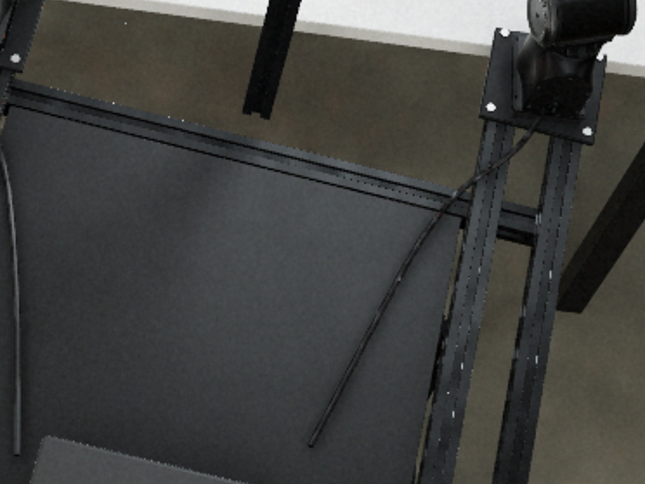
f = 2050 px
(1) Tell me the distance from the viewpoint to the surface at column 144, row 189. [centimeters] Format: JSON
Solution: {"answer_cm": 208}
(2) The surface at column 330, row 181 — depth? [centimeters] Format: JSON
Solution: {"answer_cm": 212}
(3) Please identify which of the surface at column 612, row 403 and the surface at column 162, row 413 is nearest the camera. Format: JSON
Solution: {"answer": "surface at column 162, row 413"}
